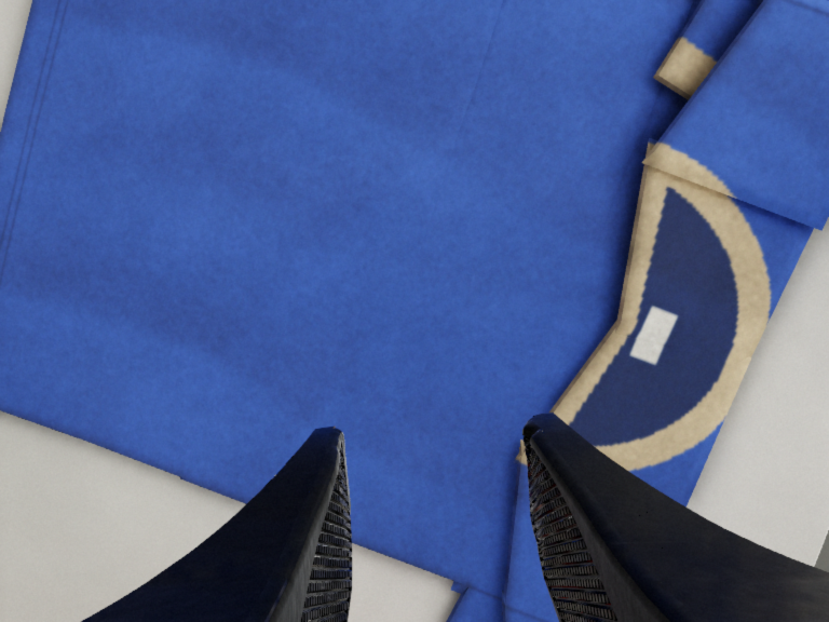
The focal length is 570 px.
Taken left-right from the claw, the spot at x=95, y=227 is located 0.16 m to the left.
Measured from the fingertips, the spot at x=689, y=343 is 0.18 m away.
The gap from the gripper tips to the spot at x=423, y=549 is around 0.18 m.
